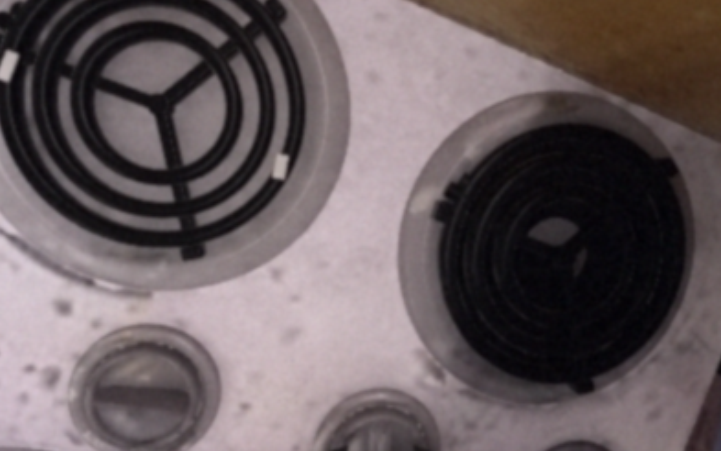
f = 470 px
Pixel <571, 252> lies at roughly 189 millimeters from the camera.
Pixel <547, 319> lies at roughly 189 millimeters from the camera.
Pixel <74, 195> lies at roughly 174 millimeters from the camera.
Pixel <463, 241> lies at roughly 194 millimeters from the camera.
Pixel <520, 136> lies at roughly 180 millimeters from the camera.
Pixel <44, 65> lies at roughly 160 millimeters from the camera.
